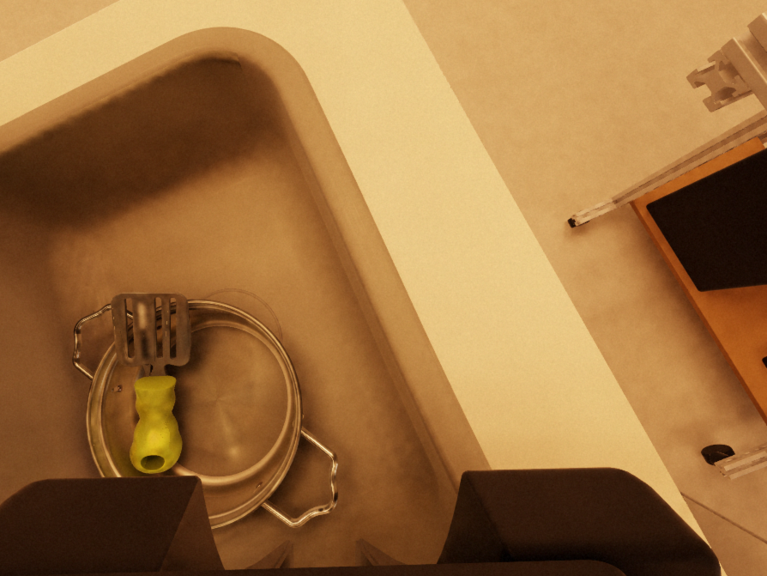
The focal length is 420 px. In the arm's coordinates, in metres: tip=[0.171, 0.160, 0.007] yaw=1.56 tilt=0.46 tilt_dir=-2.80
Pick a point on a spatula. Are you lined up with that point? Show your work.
Spatula: pixel (162, 446)
Going straight down, the gripper lands at: (345, 478)
Error right in the picture ≈ -0.082 m
Error up in the picture ≈ 0.018 m
Picture right, in the arm's axes = (cos(yaw), sin(yaw)) = (cos(1.56), sin(1.56)) = (0.011, 1.000)
Picture up, in the arm's axes = (-sin(yaw), cos(yaw)) = (-1.000, 0.011)
Move = error right × picture right + error up × picture up = -0.082 × (0.011, 1.000) + 0.018 × (-1.000, 0.011) = (-0.019, -0.082) m
Goal = tip + move = (0.171, 0.160) + (-0.019, -0.082) = (0.152, 0.078) m
Length of the move = √((-0.019)² + (-0.082)²) = 0.084 m
Lined up (within 0.02 m)? 0.084 ≥ 0.02, so no
